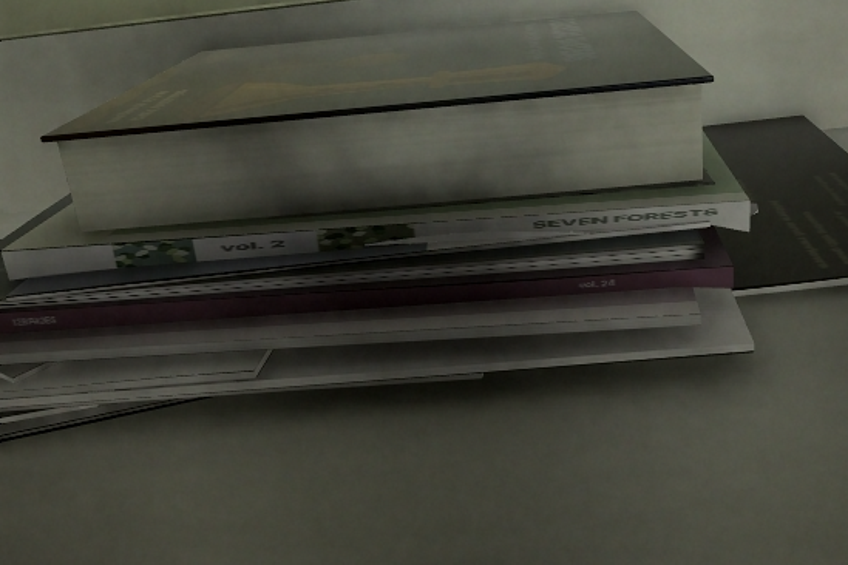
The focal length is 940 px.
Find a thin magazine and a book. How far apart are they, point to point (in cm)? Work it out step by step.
Thin magazine: at (470, 244), depth ≈ 32.0 cm
Book: at (533, 121), depth ≈ 33.1 cm
Offset across the image ≈ 4.9 cm
Depth offset = 33.1 - 32.0 = 1.1 cm
Total distance = sqrt(offset across the image^2 + depth offset^2) = sqrt(4.9^2 + 1.1^2) = 5.0 cm
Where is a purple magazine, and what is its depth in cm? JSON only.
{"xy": [632, 278], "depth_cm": 30.7}
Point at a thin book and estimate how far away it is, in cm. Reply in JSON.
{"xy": [725, 204], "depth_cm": 31.7}
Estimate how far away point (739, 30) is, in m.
0.514
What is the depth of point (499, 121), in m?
0.331
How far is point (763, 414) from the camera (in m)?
0.275
